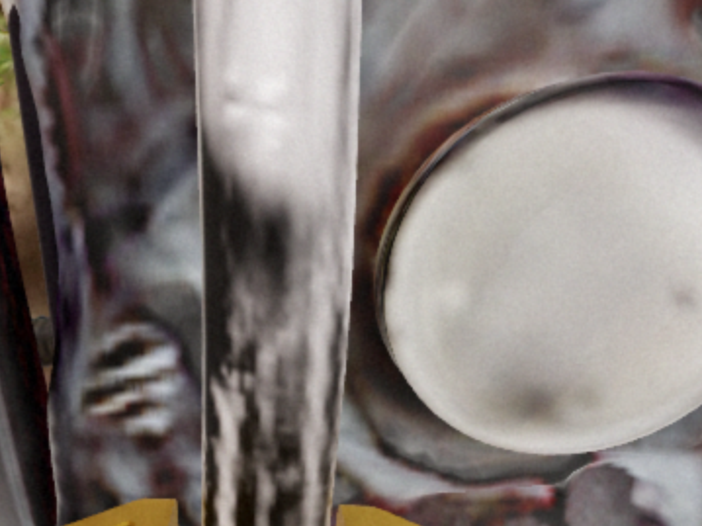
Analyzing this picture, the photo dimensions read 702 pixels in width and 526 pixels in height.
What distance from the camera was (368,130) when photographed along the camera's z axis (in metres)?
0.123

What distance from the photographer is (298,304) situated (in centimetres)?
7.1

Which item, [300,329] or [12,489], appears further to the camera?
[12,489]

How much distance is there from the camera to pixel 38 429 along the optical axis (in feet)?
0.462

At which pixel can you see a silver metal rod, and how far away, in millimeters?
(282, 75), 67 millimeters

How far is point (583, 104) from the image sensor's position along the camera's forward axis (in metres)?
0.112

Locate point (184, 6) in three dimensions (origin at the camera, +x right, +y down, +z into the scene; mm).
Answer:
(-27, -41, 118)

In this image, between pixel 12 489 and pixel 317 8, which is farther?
pixel 12 489

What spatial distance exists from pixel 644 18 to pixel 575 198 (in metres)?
0.030

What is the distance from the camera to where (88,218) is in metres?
0.126

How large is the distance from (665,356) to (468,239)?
33 mm

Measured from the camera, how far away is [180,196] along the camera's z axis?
0.124m

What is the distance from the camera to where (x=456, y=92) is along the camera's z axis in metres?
0.123

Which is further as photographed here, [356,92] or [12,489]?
[12,489]

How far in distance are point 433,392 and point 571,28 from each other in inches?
2.32

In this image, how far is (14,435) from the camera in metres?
0.136

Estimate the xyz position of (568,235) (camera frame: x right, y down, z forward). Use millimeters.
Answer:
(30, -4, 113)
